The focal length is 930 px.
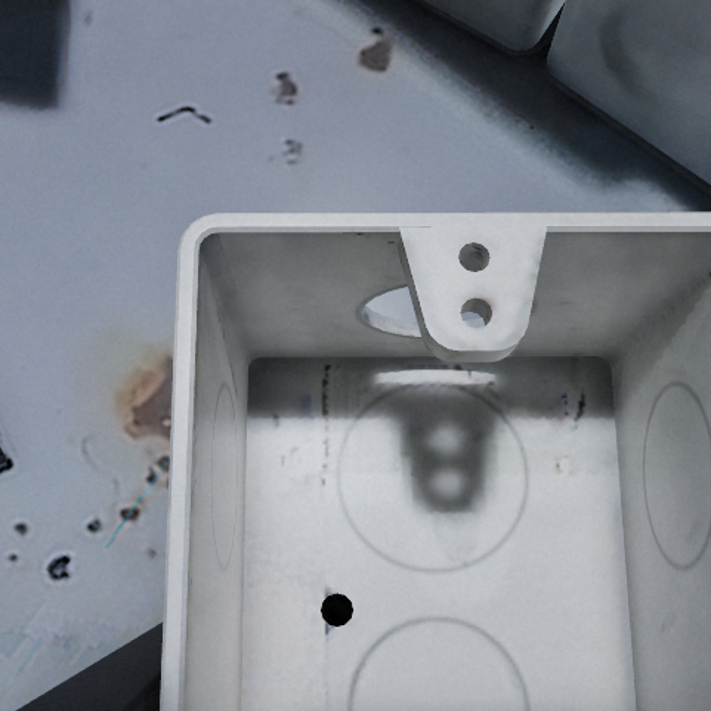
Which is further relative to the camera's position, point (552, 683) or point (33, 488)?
point (33, 488)

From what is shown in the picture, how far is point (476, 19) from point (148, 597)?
0.116 meters

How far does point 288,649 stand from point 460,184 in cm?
8.8

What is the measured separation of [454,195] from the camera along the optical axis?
169 mm

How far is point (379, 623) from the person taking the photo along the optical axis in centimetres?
12.7

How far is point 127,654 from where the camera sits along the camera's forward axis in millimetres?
92

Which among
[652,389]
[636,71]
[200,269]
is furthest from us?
[636,71]

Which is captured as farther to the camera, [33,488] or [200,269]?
[33,488]

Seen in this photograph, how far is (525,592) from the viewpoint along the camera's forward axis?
0.129 m

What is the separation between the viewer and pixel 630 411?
0.129 metres

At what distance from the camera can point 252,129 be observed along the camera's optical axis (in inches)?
6.74

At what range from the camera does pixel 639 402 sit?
0.412 feet

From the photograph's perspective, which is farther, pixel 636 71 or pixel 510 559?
pixel 636 71

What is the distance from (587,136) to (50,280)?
0.327 ft

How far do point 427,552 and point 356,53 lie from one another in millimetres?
95

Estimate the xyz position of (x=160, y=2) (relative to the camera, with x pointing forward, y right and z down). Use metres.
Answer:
(0.177, -0.037, -0.066)

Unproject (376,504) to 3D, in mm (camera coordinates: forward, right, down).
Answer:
(131, 3, 21)

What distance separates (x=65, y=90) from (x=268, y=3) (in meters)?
0.041

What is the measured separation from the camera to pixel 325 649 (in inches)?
4.96

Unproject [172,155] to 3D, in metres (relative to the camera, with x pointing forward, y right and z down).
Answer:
(0.170, -0.033, -0.036)

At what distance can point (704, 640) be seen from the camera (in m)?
0.104

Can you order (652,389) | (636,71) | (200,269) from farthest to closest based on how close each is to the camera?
(636,71)
(652,389)
(200,269)

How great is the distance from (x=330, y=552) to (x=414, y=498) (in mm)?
14
